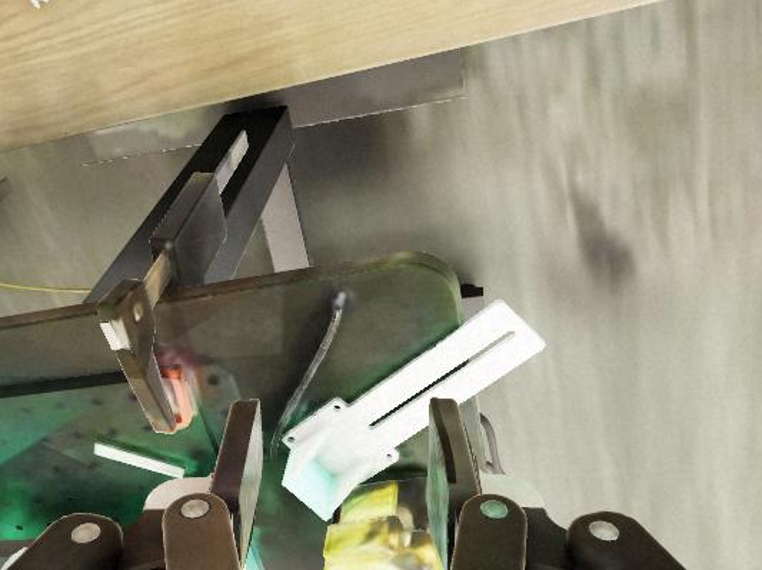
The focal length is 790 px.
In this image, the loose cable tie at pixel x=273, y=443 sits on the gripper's left.
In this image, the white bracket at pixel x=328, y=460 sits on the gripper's left.
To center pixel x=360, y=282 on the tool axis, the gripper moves 1.0 cm to the right and 6.7 cm down.
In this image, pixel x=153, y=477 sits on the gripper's left.
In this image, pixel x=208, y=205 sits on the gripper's left.
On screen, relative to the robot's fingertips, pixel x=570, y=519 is lower.
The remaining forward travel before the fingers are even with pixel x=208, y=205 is 36.8 cm.
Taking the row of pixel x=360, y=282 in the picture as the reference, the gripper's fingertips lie below it.
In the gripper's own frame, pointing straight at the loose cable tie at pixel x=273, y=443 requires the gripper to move down.
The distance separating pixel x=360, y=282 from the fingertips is 25.7 cm.
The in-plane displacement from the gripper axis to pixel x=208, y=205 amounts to 9.5 cm to the left and 6.0 cm down.
